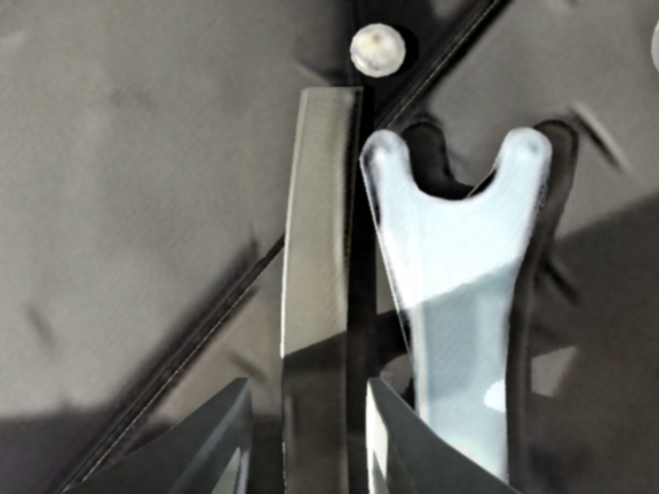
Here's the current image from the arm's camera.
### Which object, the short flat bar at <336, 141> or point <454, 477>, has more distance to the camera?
the short flat bar at <336, 141>

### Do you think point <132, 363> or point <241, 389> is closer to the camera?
point <241, 389>

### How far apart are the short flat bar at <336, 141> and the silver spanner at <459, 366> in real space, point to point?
0.058 m

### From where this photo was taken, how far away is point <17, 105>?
0.123 m

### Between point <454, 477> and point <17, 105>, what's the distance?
0.127 m

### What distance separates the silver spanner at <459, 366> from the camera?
0.111 m

